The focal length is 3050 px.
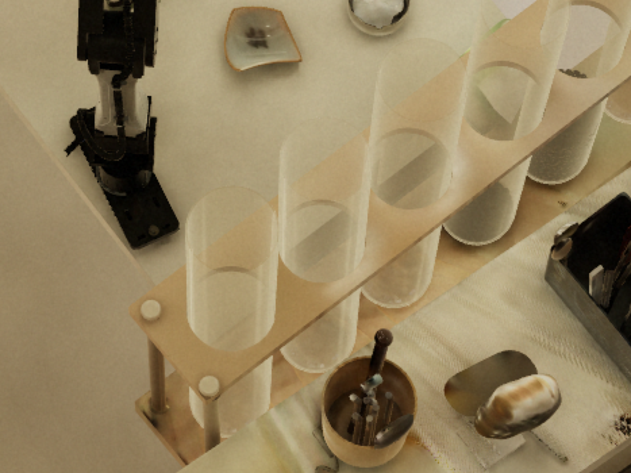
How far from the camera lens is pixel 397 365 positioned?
138.99 inches

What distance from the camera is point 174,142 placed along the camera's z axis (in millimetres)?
3986

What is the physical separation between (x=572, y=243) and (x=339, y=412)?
1.134ft

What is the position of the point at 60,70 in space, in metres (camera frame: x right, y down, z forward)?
(-0.335, -0.217, 4.017)

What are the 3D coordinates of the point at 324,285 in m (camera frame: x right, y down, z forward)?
(0.011, 0.056, 3.497)

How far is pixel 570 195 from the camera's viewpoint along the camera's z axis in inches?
155.25

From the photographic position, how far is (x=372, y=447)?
349.4 cm

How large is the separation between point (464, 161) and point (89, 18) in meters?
0.466

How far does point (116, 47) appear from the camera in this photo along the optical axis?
11.740ft

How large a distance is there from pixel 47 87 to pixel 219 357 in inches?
26.88

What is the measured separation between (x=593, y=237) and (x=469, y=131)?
0.802 feet

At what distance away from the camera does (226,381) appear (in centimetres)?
345.3

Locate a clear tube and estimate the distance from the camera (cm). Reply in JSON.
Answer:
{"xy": [503, 81], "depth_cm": 341.6}

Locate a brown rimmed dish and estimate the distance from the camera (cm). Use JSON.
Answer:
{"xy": [245, 34], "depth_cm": 402.9}

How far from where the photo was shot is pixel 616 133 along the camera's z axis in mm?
3976

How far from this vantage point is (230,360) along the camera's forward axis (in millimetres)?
3462
